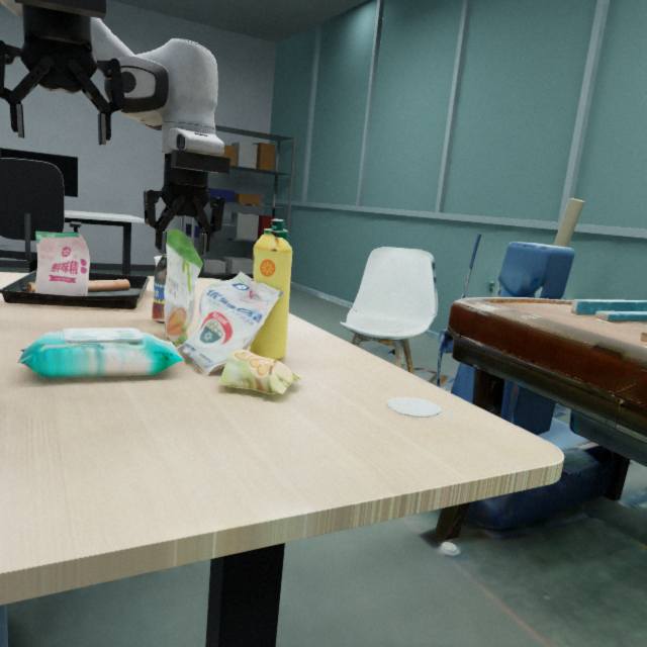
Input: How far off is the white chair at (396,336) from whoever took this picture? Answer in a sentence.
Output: From where the picture was taken, the white chair at (396,336) is about 2.62 meters away.
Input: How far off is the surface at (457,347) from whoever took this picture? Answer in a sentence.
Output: From where the picture was taken, the surface at (457,347) is about 1.57 meters away.
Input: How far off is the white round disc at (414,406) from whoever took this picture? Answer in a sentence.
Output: From where the picture was taken, the white round disc at (414,406) is about 0.77 meters away.
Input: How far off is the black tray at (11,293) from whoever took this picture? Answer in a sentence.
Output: From where the picture was taken, the black tray at (11,293) is about 1.15 meters away.
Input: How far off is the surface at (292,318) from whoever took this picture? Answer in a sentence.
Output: From where the picture was taken, the surface at (292,318) is about 1.30 meters away.
